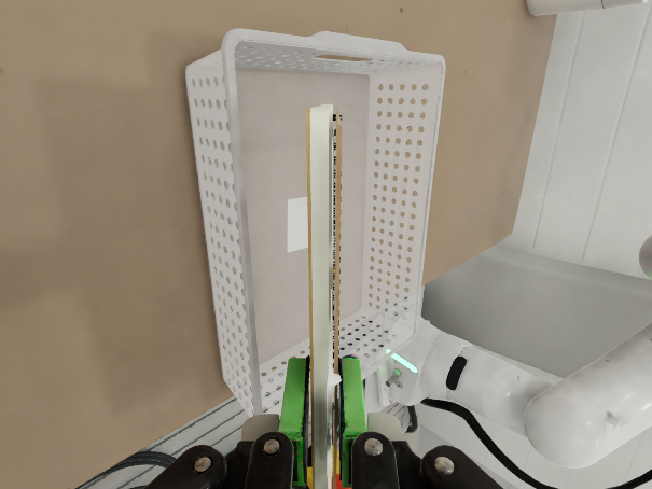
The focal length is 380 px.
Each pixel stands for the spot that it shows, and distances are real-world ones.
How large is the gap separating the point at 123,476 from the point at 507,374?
610mm

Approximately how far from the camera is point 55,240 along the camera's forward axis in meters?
0.231

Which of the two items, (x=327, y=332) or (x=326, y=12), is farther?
(x=326, y=12)

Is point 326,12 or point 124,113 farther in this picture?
point 326,12

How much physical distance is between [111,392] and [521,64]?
0.697 meters

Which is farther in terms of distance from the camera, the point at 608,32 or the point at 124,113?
the point at 608,32

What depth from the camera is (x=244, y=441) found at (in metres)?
0.116

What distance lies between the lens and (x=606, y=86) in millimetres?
1464

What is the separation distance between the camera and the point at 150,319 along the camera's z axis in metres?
0.286

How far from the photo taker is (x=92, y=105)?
226 millimetres

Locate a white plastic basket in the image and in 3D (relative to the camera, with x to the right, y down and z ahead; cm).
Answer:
(267, 139), at (-4.7, -8.5, 31.4)

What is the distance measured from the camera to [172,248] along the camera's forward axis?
28.4cm

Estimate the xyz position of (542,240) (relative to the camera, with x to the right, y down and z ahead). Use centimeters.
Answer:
(100.4, -1.7, 176.9)

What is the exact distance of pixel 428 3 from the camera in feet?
1.358

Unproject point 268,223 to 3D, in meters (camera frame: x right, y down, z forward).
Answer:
(-0.050, -0.018, 0.338)

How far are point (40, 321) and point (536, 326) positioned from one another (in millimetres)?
1915

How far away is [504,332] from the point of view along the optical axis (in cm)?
185.8

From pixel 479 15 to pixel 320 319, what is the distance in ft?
1.712
